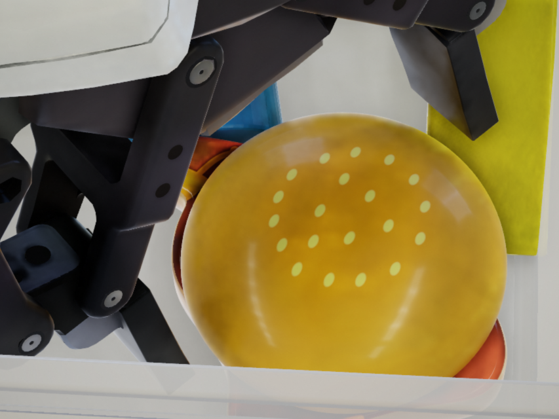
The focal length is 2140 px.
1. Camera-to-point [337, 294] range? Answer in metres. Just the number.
0.452
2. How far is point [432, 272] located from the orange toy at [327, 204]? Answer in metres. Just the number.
0.027
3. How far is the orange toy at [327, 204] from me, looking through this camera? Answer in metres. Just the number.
0.460
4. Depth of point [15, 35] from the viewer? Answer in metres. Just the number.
0.264
